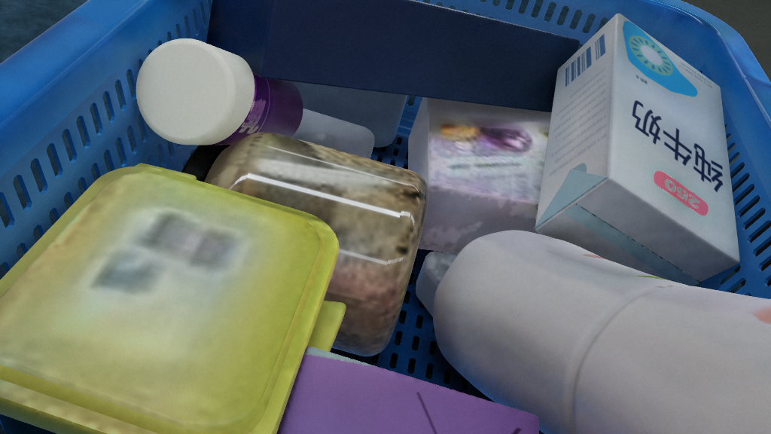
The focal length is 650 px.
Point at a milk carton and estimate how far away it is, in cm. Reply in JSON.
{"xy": [652, 174], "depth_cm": 23.9}
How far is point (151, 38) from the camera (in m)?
0.23
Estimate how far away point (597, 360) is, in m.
0.16
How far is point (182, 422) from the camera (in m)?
0.14
